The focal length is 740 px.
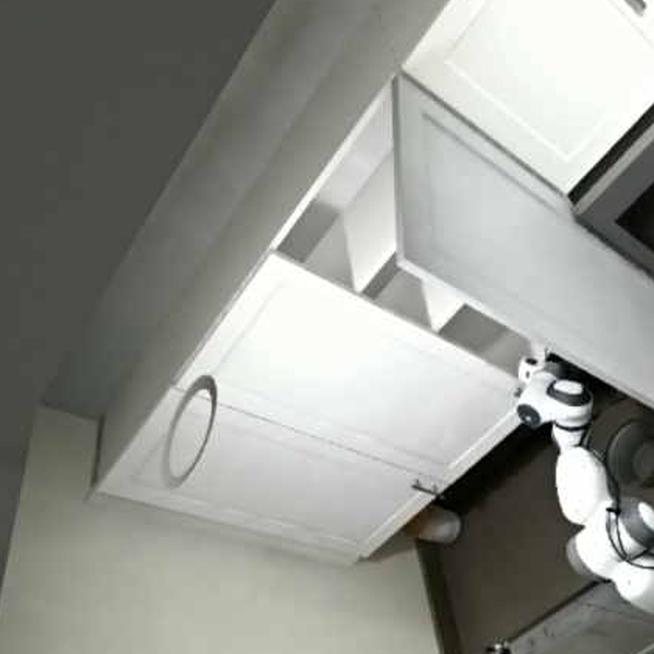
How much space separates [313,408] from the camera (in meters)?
1.98

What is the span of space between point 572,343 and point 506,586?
1456 millimetres

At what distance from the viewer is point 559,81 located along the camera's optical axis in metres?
1.46

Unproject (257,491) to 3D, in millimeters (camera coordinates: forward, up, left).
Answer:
(2190, -491, 200)

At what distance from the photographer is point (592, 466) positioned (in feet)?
4.94

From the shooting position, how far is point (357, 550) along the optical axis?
245.0cm

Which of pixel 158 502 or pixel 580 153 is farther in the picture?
pixel 158 502

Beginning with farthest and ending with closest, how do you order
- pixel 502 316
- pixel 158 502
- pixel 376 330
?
pixel 158 502 → pixel 376 330 → pixel 502 316

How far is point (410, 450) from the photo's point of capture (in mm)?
2139

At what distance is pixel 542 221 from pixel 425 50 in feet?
1.29

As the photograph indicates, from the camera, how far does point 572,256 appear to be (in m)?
1.52

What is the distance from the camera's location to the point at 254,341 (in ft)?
5.95

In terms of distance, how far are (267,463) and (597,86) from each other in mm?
1281

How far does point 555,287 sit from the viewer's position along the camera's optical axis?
1405 mm

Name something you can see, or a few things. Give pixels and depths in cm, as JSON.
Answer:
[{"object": "gray container", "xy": [632, 439], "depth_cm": 219.7}]

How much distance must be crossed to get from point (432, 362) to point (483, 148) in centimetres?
61.1

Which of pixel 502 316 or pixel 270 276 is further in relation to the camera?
pixel 270 276

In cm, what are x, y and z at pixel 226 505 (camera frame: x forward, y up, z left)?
(221.8, -53.7, 29.4)
